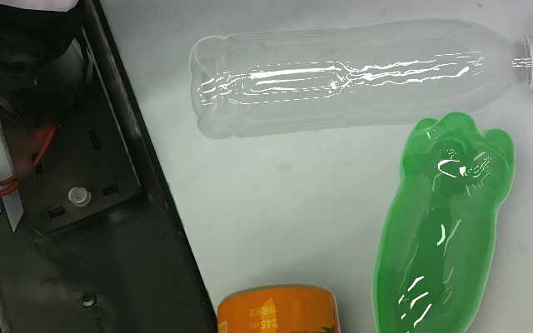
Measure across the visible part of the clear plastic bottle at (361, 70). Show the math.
Actual span ~ 5.8 cm
Edge pixels: (357, 25), (366, 126)
Span in the image = sqrt((366 - 357)**2 + (126 - 25)**2) = 101 px
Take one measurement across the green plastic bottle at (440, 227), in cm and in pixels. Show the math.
Actual span ~ 5.9 cm
Edge pixels: (386, 213), (495, 242)
Span in the image = sqrt((495 - 386)**2 + (242 - 213)**2) = 113 px
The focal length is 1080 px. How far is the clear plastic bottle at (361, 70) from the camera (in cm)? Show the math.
Distance from the camera = focal length * actual span / span in the image = 1080 * 5.8 / 101 = 62.0 cm
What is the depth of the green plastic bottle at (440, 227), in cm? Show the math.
Distance from the camera = focal length * actual span / span in the image = 1080 * 5.9 / 113 = 56.4 cm
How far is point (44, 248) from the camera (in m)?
0.654
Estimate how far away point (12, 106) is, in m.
0.640
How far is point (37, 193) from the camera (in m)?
0.647
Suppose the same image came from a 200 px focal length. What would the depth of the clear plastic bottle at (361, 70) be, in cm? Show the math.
Distance from the camera = focal length * actual span / span in the image = 200 * 5.8 / 101 = 11.5 cm
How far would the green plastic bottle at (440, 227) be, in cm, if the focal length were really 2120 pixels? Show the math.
Distance from the camera = focal length * actual span / span in the image = 2120 * 5.9 / 113 = 110.7 cm
